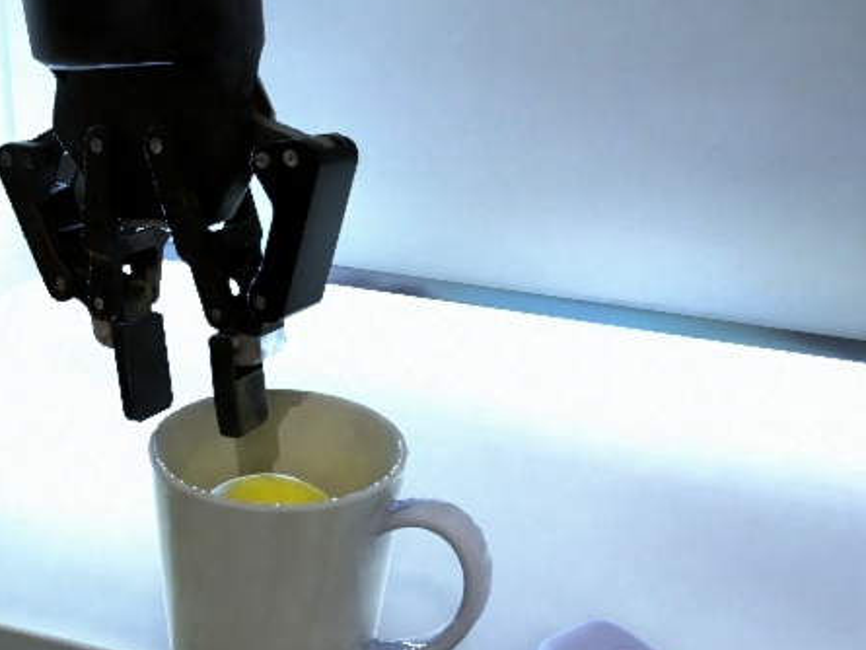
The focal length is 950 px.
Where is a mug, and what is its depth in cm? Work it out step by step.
Location: (248, 580)
Endpoints: (161, 566), (480, 528)
Size in pixels = sqrt((480 - 161)**2 + (566 - 528)**2) = 321 px
Real size ~ 11.1 cm
Distance from the camera = focal length * real size / size in pixels = 950 * 11.1 / 321 = 32.9 cm
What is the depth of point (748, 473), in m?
0.565
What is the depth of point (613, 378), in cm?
69.1
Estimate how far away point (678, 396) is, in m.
0.669
